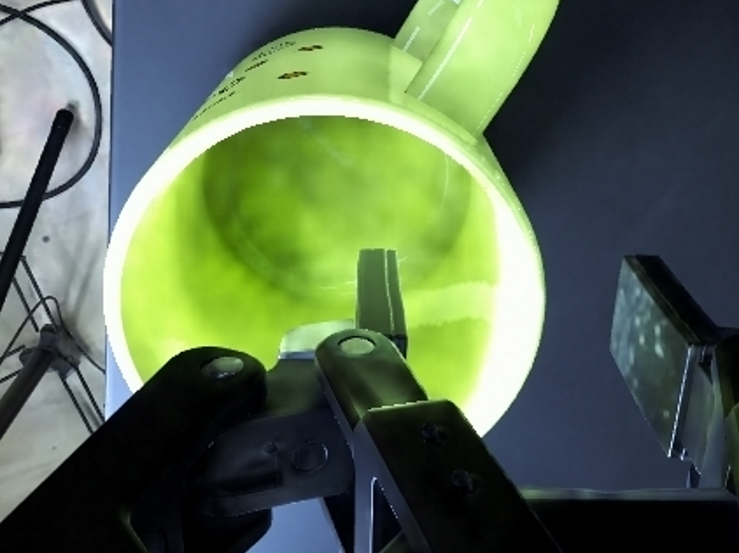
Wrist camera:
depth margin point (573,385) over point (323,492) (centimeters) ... 16
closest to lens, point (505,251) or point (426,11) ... point (505,251)
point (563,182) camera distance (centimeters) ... 26
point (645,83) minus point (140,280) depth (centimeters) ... 7
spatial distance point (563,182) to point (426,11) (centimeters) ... 7
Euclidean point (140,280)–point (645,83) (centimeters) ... 15
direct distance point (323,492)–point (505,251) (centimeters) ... 8
